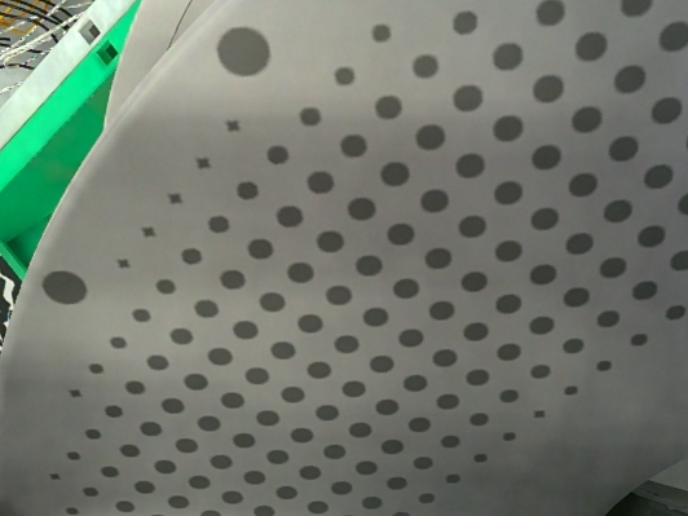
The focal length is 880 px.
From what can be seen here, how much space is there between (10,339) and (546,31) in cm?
5.9

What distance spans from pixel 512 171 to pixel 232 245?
0.086 feet

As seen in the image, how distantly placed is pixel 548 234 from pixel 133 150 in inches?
1.49

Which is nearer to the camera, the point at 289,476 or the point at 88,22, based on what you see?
the point at 289,476

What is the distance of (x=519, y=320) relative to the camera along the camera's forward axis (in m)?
0.087

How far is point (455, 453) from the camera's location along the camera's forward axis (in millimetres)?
99

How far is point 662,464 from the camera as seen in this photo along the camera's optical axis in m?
0.101

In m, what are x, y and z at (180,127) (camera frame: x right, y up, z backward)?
(-0.014, 0.011, -0.073)

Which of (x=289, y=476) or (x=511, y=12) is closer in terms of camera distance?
(x=511, y=12)

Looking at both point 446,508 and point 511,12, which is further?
point 446,508

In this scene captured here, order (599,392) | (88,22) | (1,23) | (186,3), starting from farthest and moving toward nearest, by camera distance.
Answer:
(1,23), (88,22), (186,3), (599,392)

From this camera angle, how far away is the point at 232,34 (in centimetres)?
6.9

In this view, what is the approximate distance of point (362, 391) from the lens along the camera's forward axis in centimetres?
9.3

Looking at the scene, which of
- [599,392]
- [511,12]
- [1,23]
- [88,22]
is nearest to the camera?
[511,12]

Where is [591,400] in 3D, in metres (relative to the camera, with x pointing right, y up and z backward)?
(0.026, -0.015, -0.094)

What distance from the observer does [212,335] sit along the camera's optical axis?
88 mm

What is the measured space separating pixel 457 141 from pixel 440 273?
0.014 meters

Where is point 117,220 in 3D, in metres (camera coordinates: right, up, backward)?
(-0.020, 0.003, -0.079)

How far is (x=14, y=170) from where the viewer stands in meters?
0.329

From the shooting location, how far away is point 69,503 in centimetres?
10.4

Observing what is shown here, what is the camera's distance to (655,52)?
2.76 inches

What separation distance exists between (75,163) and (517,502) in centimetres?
30.5
